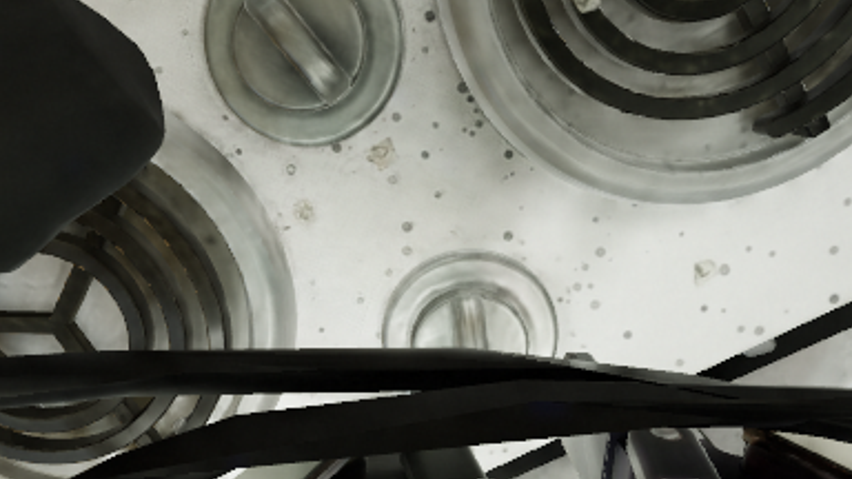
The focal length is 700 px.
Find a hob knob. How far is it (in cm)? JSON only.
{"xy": [276, 29], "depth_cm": 16.8}
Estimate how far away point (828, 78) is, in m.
0.17
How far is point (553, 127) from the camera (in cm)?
18.1
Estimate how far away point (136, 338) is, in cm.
19.6
